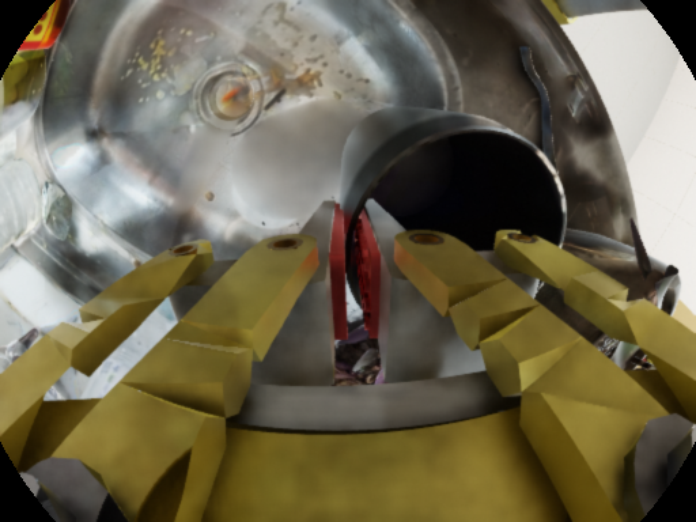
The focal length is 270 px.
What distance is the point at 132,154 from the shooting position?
269 mm

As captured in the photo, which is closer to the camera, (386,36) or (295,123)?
(386,36)

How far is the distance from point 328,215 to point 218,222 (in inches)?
12.08

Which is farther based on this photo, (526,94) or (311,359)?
(526,94)

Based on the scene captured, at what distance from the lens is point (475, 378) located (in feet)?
0.071

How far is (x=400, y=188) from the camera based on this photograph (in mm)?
166

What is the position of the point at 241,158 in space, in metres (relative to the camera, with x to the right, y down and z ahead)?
(-0.132, -0.127, 0.299)

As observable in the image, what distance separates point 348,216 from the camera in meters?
0.083

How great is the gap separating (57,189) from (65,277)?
0.370ft

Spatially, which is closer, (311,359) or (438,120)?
(311,359)

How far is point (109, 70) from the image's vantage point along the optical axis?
7.60 inches

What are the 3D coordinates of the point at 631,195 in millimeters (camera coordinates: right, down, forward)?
(379, -88, 209)

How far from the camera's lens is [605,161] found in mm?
198

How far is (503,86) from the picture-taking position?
172 mm

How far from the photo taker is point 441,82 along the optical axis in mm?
177

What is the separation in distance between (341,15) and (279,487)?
317 mm

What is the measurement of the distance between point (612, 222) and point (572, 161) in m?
0.148
